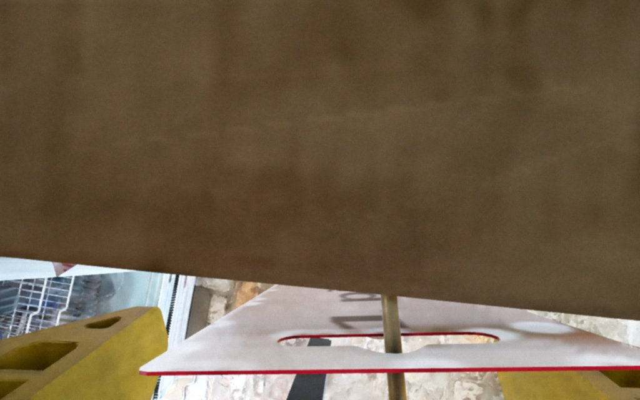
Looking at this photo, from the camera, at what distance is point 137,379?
0.284 feet

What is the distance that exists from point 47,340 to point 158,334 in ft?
0.081

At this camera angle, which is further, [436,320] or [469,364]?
[436,320]

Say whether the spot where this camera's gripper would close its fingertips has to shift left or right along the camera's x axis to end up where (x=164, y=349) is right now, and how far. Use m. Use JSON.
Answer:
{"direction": "left", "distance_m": 0.041}

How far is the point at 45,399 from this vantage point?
60 mm

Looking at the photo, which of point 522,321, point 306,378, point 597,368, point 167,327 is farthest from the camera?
point 167,327

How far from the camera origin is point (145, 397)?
0.090 metres

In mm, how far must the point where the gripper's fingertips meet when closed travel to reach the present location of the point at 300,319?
31

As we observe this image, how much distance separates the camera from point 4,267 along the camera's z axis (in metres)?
0.712

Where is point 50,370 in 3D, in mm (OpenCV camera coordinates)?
(-44, 28, 65)

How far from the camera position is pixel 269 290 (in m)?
0.124

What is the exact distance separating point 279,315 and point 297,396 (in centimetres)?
45.4

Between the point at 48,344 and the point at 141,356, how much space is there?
1.9 cm

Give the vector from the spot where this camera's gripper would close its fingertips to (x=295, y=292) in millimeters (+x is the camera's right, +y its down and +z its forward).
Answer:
(-9, -5, 15)

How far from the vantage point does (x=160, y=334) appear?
0.096 m

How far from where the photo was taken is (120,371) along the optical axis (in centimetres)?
8.0

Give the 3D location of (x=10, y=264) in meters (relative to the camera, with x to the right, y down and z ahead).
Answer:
(-0.573, 0.120, 0.726)

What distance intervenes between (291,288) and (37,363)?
0.222 ft

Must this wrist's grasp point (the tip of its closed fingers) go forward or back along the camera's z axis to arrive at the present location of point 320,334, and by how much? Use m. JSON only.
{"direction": "back", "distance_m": 0.042}

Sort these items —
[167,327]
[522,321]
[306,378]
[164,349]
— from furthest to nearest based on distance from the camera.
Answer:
1. [167,327]
2. [306,378]
3. [164,349]
4. [522,321]

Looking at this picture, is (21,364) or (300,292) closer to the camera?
(21,364)

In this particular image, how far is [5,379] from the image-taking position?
6.2 centimetres

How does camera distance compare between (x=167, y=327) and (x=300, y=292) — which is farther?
(x=167, y=327)

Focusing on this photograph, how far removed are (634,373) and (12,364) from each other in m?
0.113

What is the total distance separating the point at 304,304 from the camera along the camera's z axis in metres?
0.086

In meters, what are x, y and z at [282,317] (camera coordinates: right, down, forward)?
(-0.007, 0.021, 0.070)
